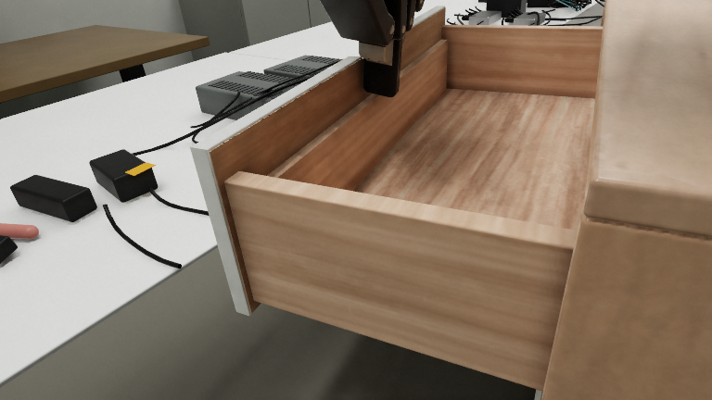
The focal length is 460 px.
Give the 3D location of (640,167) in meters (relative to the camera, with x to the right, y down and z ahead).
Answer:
(0.067, -0.008, 0.108)

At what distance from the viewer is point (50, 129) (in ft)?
2.631

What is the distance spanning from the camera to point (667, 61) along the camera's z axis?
177mm

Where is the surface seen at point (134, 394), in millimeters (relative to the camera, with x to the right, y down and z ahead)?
(-149, 132, 310)

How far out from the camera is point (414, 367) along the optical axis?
31.3cm

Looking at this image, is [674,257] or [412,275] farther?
[412,275]

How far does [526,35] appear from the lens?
1.273 feet

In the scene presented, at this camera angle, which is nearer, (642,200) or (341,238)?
(642,200)

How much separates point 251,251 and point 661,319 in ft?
0.485

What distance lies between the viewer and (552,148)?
0.314m

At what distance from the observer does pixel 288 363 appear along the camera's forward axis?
32.3 cm

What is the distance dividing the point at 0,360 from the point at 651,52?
46.6cm

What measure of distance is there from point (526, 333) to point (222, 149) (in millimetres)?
130

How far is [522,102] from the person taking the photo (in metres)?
0.394

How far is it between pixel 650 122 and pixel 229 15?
2101 mm

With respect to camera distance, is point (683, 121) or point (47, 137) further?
point (47, 137)

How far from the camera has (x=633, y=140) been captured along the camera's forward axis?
0.121m
